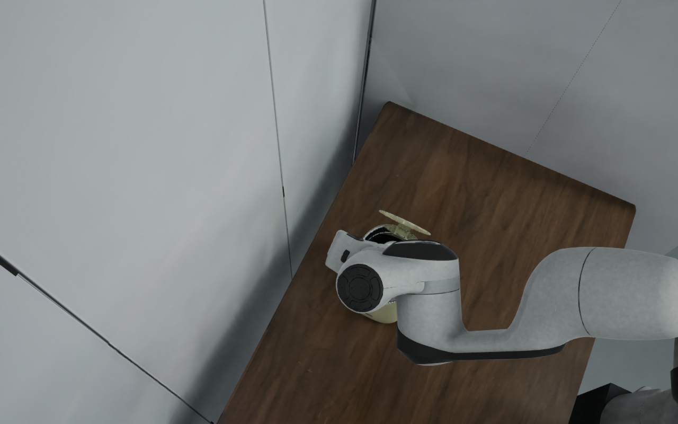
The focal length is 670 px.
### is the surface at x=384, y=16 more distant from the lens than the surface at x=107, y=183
Yes

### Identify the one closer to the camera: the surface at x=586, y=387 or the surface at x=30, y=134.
The surface at x=30, y=134

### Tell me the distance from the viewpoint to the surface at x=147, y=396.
109 cm

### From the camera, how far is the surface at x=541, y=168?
148 cm

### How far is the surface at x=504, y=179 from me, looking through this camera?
146 cm

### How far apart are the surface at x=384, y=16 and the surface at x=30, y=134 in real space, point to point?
91 cm

